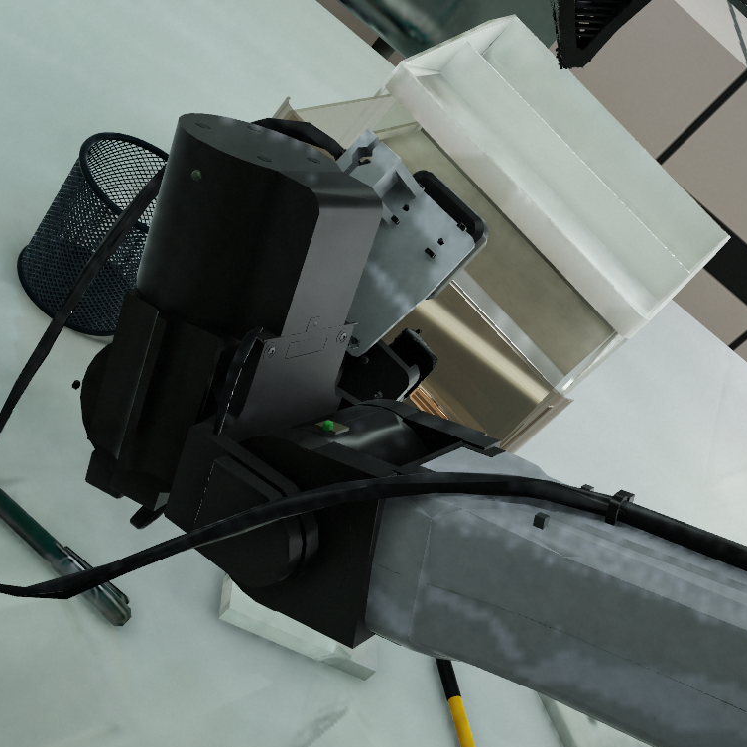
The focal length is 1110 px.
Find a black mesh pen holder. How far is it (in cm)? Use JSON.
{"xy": [46, 281], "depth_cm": 65.5}
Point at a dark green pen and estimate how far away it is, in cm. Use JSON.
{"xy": [39, 537], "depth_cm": 54.6}
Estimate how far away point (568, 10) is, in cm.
64.9
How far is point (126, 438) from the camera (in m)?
0.380
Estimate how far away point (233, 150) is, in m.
0.352
